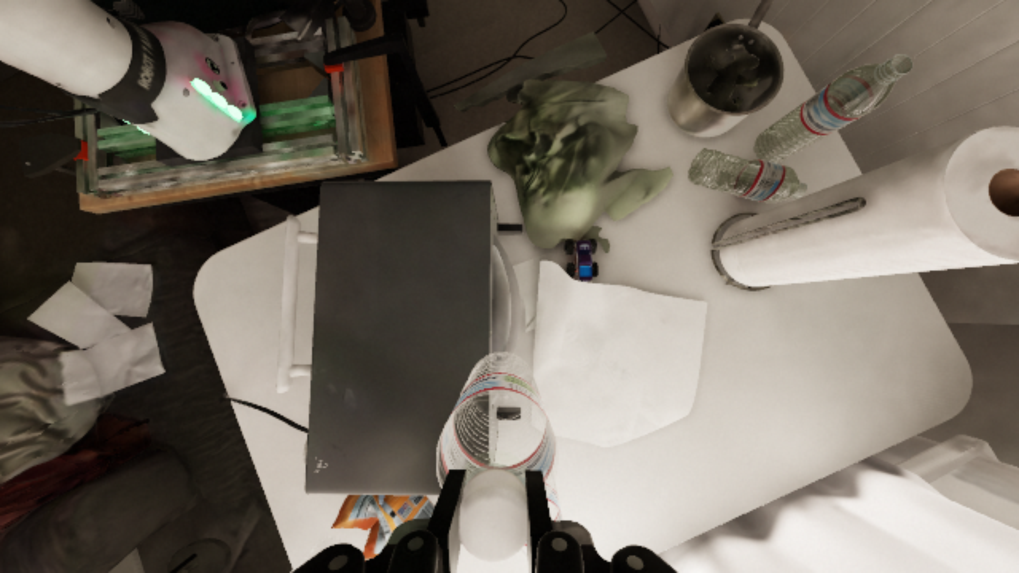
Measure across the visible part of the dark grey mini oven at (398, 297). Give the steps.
Actual span ≈ 34.7 cm
Endpoints: (395, 494), (400, 181)
Span in pixels = √((400 - 395)² + (494 - 181)²) = 313 px
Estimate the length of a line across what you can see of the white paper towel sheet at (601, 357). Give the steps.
Actual span ≈ 28.7 cm
Endpoints: (534, 341), (697, 381)
Span in pixels = √((697 - 534)² + (381 - 341)²) = 168 px
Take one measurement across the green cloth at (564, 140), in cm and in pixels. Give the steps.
Actual span ≈ 32.9 cm
Endpoints: (521, 65), (605, 211)
Span in pixels = √((605 - 521)² + (211 - 65)²) = 168 px
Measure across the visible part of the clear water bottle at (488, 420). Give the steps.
Actual span ≈ 5.1 cm
Endpoints: (449, 418), (550, 425)
Span in pixels = √((550 - 449)² + (425 - 418)²) = 101 px
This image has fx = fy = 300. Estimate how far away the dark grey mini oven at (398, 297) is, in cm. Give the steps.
Depth = focal length × actual span / span in pixels = 300 × 34.7 / 313 = 33.3 cm
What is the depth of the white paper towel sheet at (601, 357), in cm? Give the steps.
Depth = focal length × actual span / span in pixels = 300 × 28.7 / 168 = 51.2 cm
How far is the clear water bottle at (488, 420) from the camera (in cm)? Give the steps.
Depth = focal length × actual span / span in pixels = 300 × 5.1 / 101 = 15.1 cm
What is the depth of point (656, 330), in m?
0.525
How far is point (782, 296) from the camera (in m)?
0.536
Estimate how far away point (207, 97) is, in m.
0.461
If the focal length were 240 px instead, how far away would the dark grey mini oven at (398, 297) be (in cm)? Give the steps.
Depth = focal length × actual span / span in pixels = 240 × 34.7 / 313 = 26.6 cm
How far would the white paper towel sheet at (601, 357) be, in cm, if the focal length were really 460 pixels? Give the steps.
Depth = focal length × actual span / span in pixels = 460 × 28.7 / 168 = 78.6 cm
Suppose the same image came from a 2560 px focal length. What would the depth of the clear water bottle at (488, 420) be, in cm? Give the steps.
Depth = focal length × actual span / span in pixels = 2560 × 5.1 / 101 = 129.3 cm
